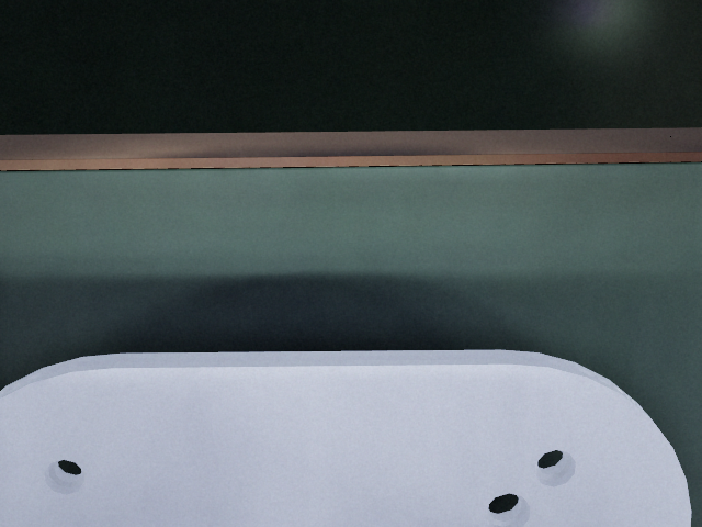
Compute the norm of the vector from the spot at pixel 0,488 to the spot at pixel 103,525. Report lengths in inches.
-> 0.5 in
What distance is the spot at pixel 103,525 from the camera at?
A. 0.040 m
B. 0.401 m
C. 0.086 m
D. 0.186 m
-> C
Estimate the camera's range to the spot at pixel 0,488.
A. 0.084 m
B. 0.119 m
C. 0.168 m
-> A
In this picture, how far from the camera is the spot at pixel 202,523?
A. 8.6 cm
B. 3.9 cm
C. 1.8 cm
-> A
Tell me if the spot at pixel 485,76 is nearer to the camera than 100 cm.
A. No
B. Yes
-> B
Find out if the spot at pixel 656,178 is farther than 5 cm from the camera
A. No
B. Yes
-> B
